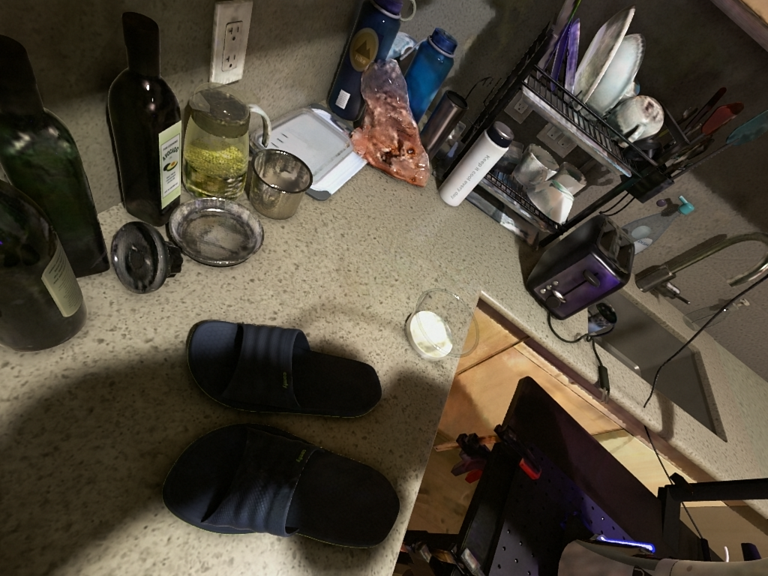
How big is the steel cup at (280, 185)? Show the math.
True span ≈ 12.3 cm
Endpoints: (279, 219), (282, 150)
Apparent span = sqrt((282 - 279)^2 + (219 - 150)^2) = 69 px
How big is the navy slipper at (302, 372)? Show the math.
True span ≈ 26.3 cm
Endpoints: (187, 361), (379, 380)
Apparent span = sqrt((379 - 187)^2 + (380 - 361)^2) = 193 px
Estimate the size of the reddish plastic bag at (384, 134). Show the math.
True span ≈ 26.7 cm
Endpoints: (365, 68), (398, 179)
Apparent span = sqrt((398 - 365)^2 + (179 - 68)^2) = 116 px
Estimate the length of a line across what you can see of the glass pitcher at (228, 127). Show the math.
True span ≈ 16.6 cm
Endpoints: (220, 197), (233, 88)
Apparent span = sqrt((233 - 220)^2 + (197 - 88)^2) = 110 px
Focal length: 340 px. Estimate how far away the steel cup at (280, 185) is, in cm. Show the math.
Depth = focal length * true span / apparent span = 340 * 12.3 / 69 = 60.6 cm
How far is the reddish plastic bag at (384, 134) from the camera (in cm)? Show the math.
Depth = focal length * true span / apparent span = 340 * 26.7 / 116 = 78.3 cm
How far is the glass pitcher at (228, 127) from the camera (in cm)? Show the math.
Depth = focal length * true span / apparent span = 340 * 16.6 / 110 = 51.3 cm
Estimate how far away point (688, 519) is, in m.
1.088
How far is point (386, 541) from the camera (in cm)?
43.8
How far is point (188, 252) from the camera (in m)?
0.487
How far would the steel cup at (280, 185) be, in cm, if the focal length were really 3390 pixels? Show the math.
Depth = focal length * true span / apparent span = 3390 * 12.3 / 69 = 604.3 cm
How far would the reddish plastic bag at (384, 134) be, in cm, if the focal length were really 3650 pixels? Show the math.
Depth = focal length * true span / apparent span = 3650 * 26.7 / 116 = 840.1 cm
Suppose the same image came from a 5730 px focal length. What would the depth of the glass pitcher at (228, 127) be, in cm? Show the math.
Depth = focal length * true span / apparent span = 5730 * 16.6 / 110 = 864.7 cm
